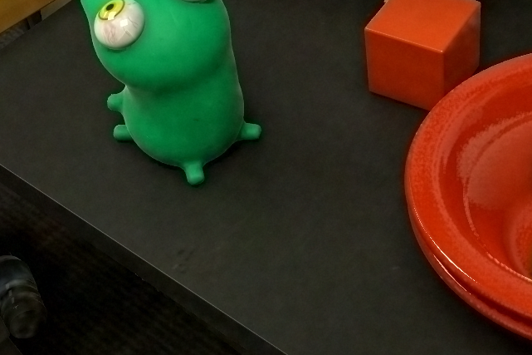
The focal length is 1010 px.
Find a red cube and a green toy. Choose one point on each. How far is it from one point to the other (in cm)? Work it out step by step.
Red cube: at (425, 43), depth ≈ 53.0 cm
Green toy: at (181, 99), depth ≈ 50.4 cm
Gap across the image ≈ 12.9 cm
Depth gap = 53.0 - 50.4 = 2.6 cm
Straight-line distance = √(gap across the image² + depth gap²) = √(12.9² + 2.6²) = 13.2 cm
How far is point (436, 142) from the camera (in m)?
0.465
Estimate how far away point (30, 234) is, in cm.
152.7
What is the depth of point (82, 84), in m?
0.614
